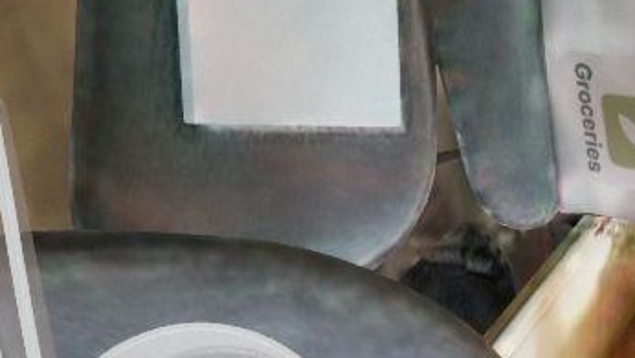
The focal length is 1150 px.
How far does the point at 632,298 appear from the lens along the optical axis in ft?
5.353

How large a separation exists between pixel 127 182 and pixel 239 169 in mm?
144

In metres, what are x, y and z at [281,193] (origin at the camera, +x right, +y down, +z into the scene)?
(-0.032, 0.013, 1.012)

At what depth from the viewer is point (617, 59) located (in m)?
1.248

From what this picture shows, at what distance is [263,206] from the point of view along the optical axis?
0.996 metres

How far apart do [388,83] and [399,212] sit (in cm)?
12.9

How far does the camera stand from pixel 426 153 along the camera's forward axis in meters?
1.140

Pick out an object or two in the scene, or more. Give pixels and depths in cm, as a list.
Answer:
- white slab [292,61]: 96.0 cm

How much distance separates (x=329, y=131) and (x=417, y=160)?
0.391 ft

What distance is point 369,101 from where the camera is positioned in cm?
105.5

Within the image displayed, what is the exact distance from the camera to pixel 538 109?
1369mm

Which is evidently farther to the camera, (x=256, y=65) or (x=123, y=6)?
(x=256, y=65)

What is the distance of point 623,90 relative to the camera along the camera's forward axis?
4.127 feet

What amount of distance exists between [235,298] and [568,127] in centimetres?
80.8

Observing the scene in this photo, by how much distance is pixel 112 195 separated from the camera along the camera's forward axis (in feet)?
2.722

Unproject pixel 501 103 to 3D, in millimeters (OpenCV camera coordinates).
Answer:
(207, -84, 1305)
